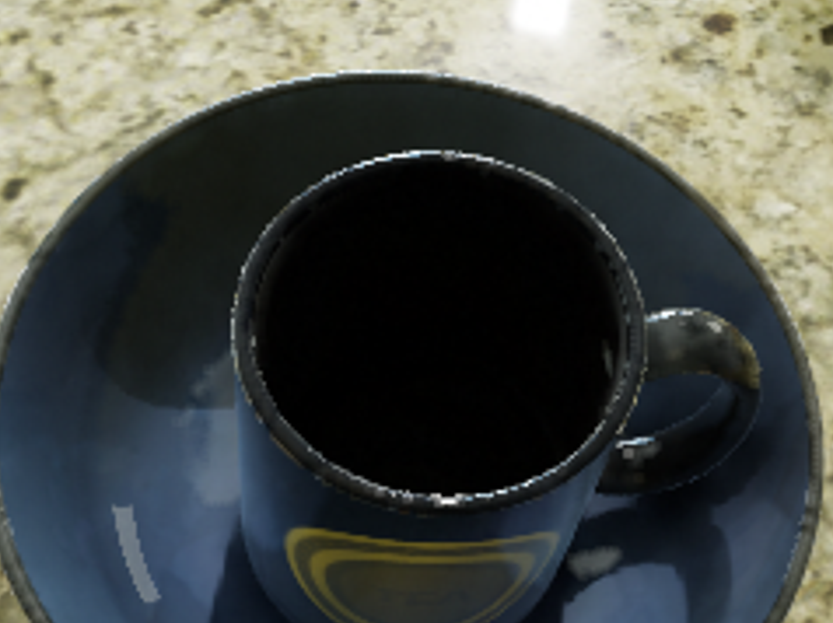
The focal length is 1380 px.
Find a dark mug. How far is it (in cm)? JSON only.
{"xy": [435, 306], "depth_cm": 35.0}
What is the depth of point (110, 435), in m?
0.336
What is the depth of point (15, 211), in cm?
39.6
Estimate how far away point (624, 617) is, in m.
0.345
